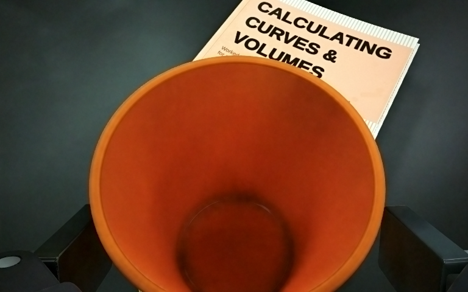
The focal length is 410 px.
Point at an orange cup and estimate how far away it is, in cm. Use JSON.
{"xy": [291, 173], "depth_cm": 16.0}
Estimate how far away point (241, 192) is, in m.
0.188
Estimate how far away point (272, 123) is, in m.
0.147
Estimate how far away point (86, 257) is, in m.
0.110
